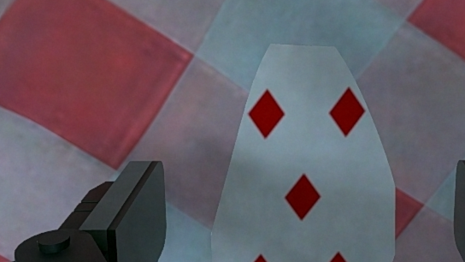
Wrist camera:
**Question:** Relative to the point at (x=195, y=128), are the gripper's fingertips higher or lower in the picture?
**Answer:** Lower.

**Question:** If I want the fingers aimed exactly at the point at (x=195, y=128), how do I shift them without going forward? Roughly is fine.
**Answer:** 0.03 meters to the left and 0.01 meters up.

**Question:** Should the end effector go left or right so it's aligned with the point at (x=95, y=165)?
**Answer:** Left.

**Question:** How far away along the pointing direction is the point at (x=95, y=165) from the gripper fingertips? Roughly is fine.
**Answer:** 0.03 meters.

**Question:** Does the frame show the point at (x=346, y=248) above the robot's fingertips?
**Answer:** No.

